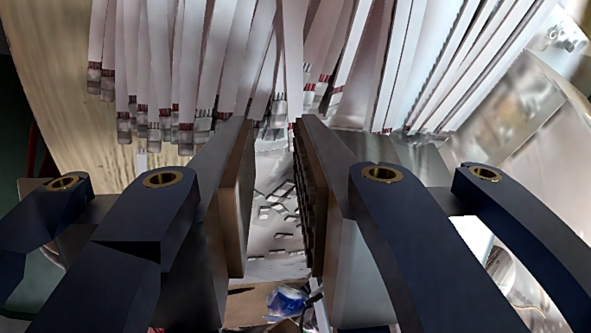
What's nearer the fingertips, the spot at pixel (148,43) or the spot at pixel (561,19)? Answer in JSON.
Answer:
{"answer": "spot at pixel (148,43)"}
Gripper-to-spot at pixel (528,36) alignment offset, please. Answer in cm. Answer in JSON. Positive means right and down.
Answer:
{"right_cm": 12.6, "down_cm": -5.5}
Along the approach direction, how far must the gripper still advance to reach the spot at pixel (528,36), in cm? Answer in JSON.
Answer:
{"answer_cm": 3.1}
